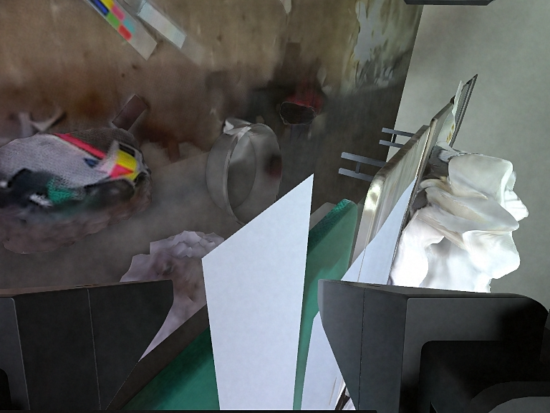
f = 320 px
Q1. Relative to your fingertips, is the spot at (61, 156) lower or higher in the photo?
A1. Higher

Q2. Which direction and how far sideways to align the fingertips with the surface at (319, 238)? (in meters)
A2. 0.047 meters to the right

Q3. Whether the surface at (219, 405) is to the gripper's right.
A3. Nope

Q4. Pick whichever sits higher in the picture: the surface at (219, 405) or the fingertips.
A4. The fingertips

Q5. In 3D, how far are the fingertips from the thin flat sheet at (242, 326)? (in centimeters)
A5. 4.2 centimeters

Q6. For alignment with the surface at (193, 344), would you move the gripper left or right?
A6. Left

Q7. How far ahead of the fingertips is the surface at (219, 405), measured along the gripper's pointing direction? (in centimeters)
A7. 2.7 centimeters

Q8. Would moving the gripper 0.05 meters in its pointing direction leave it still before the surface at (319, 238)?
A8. Yep

